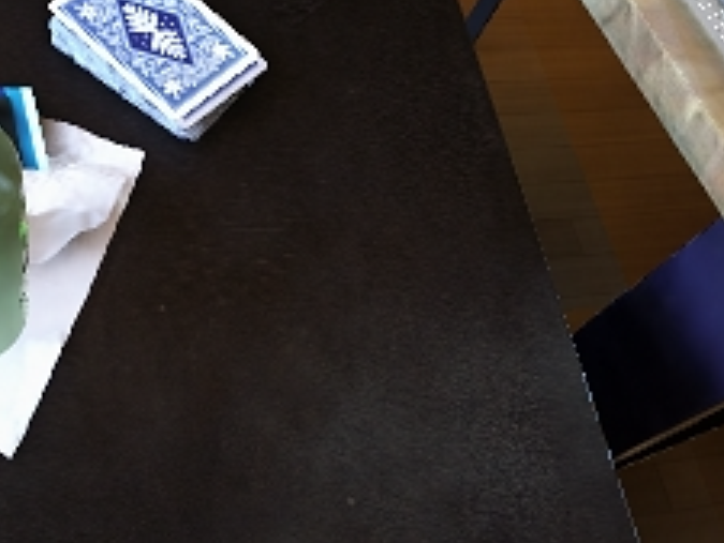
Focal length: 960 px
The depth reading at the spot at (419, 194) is 50 centimetres.
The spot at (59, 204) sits 40 centimetres from the camera.
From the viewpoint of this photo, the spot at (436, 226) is 50 centimetres away.
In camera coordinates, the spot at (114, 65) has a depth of 46 centimetres.
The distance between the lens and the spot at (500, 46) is 163 centimetres.
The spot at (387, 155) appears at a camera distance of 51 centimetres.
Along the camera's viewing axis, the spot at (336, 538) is 41 centimetres out.
